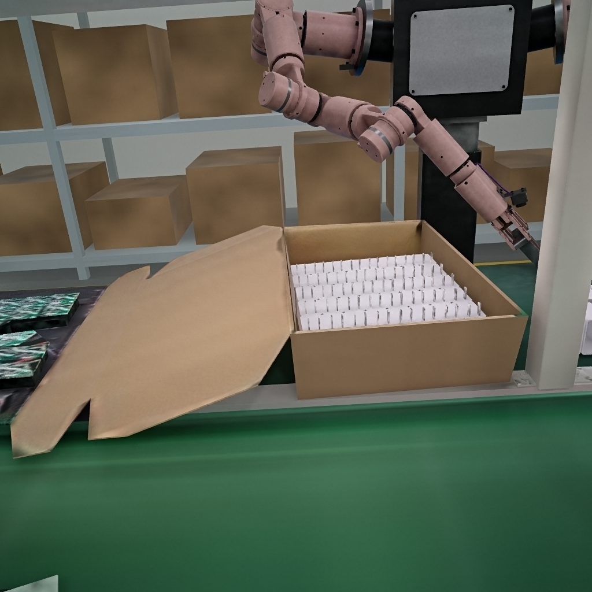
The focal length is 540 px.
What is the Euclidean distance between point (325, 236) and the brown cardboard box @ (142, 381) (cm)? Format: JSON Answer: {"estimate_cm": 45.7}
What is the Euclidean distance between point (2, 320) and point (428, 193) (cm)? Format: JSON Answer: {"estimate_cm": 98.5}
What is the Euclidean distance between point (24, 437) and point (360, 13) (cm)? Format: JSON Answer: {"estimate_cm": 110.7}
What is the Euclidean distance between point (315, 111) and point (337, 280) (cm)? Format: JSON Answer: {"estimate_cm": 43.0}
